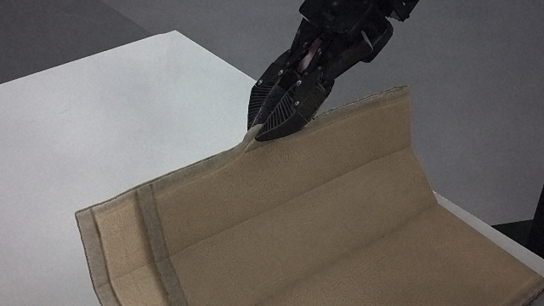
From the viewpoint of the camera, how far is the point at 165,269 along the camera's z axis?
2.254 feet

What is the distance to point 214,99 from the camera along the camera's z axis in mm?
1076

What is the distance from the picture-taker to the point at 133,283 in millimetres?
678

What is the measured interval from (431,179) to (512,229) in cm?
66.7

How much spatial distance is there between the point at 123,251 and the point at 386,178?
334 mm

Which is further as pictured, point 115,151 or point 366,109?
point 115,151

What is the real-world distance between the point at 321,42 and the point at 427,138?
173.5 centimetres

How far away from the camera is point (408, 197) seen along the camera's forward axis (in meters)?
0.84

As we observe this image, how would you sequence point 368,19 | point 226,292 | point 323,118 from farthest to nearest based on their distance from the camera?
point 323,118
point 226,292
point 368,19

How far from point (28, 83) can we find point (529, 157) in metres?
1.72

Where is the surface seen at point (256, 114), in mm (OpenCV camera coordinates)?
(-16, -39, 707)

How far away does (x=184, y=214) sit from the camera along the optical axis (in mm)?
693

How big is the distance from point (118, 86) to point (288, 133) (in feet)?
1.61

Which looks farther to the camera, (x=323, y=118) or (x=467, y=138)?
(x=467, y=138)

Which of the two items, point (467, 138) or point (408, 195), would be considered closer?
point (408, 195)

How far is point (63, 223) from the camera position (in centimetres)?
83.5

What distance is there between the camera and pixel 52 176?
2.981 ft

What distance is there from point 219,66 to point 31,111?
310mm

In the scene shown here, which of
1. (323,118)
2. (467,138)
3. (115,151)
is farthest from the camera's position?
(467,138)

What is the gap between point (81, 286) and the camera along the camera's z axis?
752 mm

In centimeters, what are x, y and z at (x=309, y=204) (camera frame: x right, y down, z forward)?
(4.2, 5.8, 78.2)

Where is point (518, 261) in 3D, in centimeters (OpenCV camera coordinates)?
(27.4, 12.0, 77.3)

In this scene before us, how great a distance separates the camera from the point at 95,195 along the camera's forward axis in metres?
0.88
